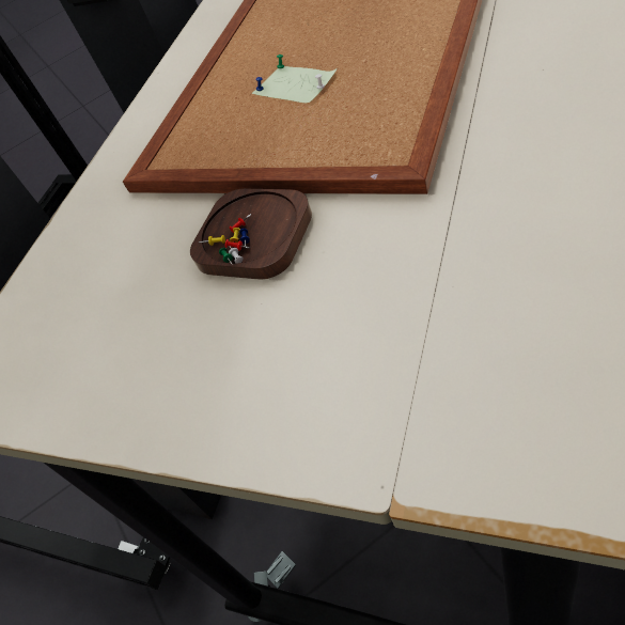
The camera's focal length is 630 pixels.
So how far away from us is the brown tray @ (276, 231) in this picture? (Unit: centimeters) 51.3 centimetres
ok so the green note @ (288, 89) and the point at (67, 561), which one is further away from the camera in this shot the point at (67, 561)
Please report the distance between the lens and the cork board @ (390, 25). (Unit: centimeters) 66.3 centimetres
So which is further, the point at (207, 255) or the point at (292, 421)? the point at (207, 255)
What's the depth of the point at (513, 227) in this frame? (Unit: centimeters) 46.4 centimetres
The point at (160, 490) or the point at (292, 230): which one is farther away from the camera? the point at (160, 490)
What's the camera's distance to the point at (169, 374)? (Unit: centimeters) 46.4 centimetres
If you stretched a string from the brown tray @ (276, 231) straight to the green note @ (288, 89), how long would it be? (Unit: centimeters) 20.1 centimetres
